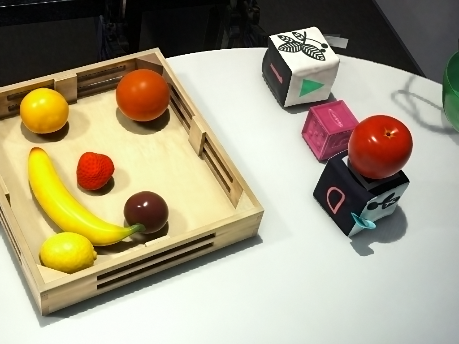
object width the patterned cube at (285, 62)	108 mm
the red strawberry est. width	44 mm
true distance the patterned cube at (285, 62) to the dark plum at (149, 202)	296 mm
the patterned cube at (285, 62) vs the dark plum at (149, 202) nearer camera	The dark plum
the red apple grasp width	76 mm
